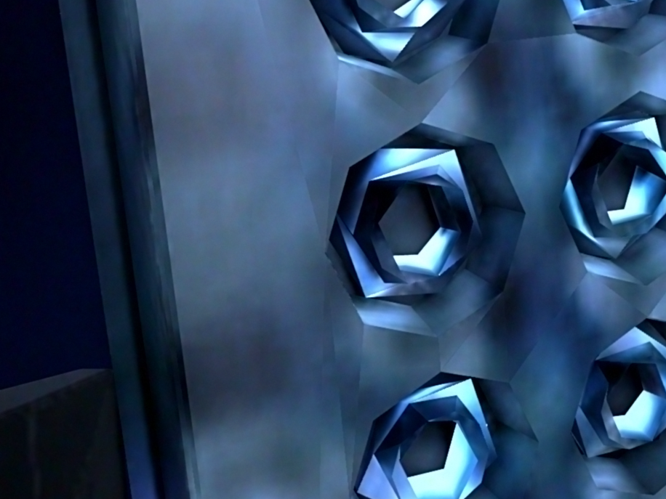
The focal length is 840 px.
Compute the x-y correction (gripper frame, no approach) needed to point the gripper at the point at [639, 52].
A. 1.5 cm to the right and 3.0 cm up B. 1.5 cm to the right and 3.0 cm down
A
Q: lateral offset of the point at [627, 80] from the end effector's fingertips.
1.3 cm to the right
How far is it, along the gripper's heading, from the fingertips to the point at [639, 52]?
0.9 cm
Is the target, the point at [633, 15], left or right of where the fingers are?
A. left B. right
B
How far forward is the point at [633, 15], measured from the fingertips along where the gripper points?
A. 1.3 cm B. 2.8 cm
A
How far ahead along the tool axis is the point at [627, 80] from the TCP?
0.8 cm
